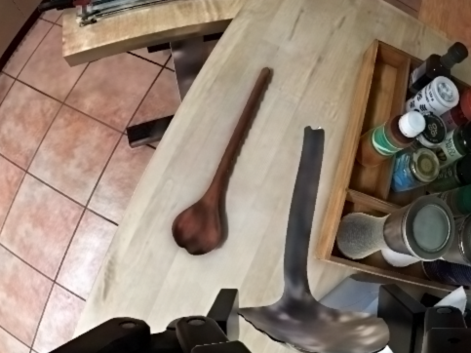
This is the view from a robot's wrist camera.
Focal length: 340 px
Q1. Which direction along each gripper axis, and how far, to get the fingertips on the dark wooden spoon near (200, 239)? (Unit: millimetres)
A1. left 111, down 21 and forward 315

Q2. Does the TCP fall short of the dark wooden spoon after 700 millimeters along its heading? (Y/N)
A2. N

